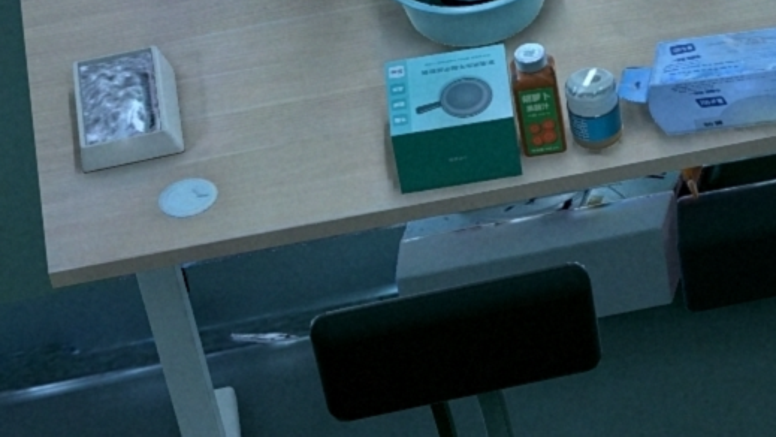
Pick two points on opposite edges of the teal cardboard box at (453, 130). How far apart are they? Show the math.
Real size ≈ 17.4 cm
Endpoints: (442, 53), (462, 184)
Size in pixels = √((462 - 442)² + (184 - 53)²) = 133 px
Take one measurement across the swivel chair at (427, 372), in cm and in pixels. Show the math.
Real size ≈ 31.6 cm
Endpoints: (323, 394), (599, 336)
Size in pixels = √((599 - 323)² + (394 - 336)²) = 282 px
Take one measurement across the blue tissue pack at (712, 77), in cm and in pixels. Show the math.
Real size ≈ 11.9 cm
Endpoints: (708, 36), (719, 130)
Size in pixels = √((719 - 708)² + (130 - 36)²) = 95 px
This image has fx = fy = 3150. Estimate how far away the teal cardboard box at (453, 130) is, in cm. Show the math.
Depth = focal length · real size / size in pixels = 3150 · 17.4 / 133 = 412.1 cm
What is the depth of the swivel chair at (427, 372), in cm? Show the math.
Depth = focal length · real size / size in pixels = 3150 · 31.6 / 282 = 353.0 cm
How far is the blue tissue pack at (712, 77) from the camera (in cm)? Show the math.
Depth = focal length · real size / size in pixels = 3150 · 11.9 / 95 = 394.6 cm
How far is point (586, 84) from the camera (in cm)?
392.2
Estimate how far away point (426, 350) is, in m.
3.512
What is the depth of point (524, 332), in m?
3.521
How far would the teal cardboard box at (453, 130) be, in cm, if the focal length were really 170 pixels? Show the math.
Depth = focal length · real size / size in pixels = 170 · 17.4 / 133 = 22.2 cm
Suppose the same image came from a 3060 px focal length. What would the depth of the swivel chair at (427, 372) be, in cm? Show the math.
Depth = focal length · real size / size in pixels = 3060 · 31.6 / 282 = 342.9 cm
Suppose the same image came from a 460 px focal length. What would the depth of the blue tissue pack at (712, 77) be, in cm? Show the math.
Depth = focal length · real size / size in pixels = 460 · 11.9 / 95 = 57.6 cm
